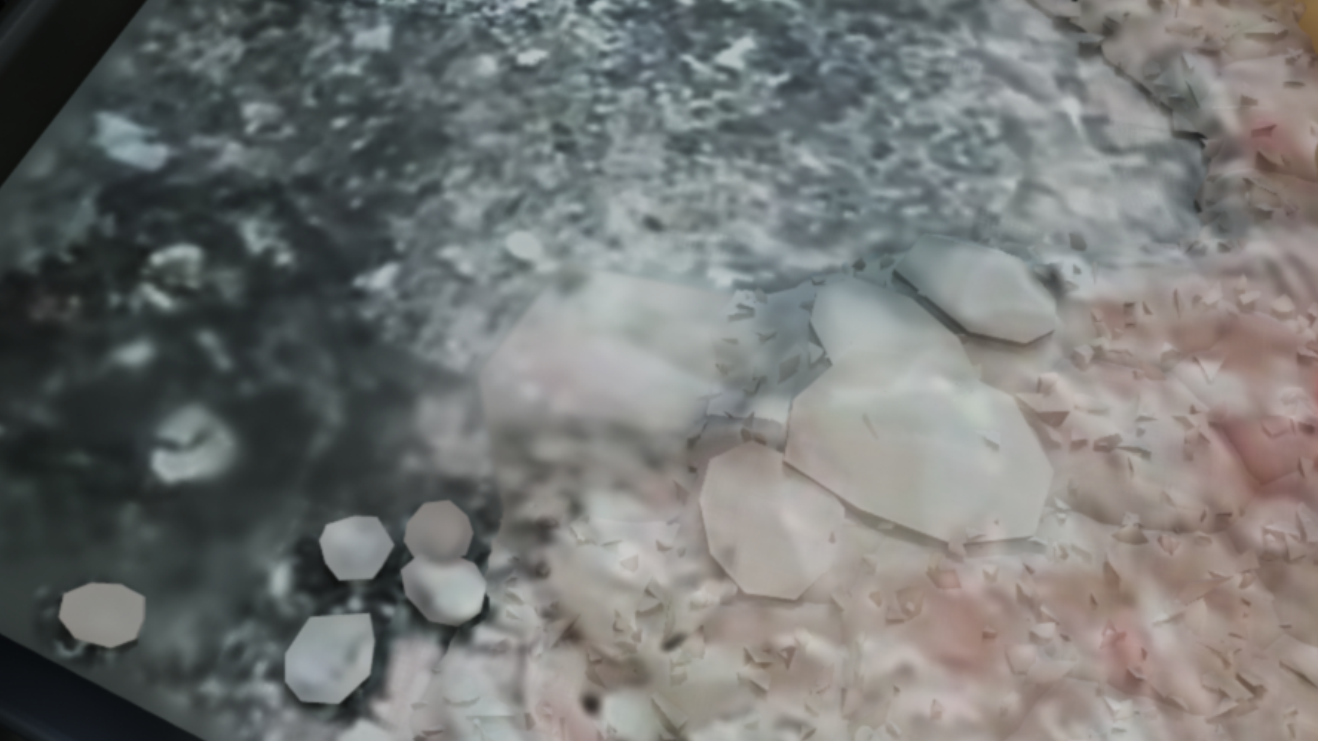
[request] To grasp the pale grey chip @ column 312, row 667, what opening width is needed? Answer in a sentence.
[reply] In reality, the pale grey chip @ column 312, row 667 is 1.5 centimetres wide.
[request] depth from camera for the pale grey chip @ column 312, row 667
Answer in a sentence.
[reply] The estimated depth of the pale grey chip @ column 312, row 667 from the camera is 22.7 centimetres.
